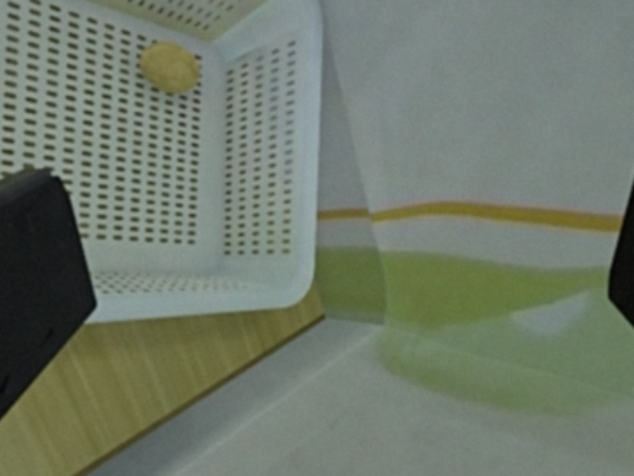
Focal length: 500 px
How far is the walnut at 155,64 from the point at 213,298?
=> 0.183 m.
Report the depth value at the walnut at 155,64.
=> 0.388 m.
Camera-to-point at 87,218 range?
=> 0.386 m.
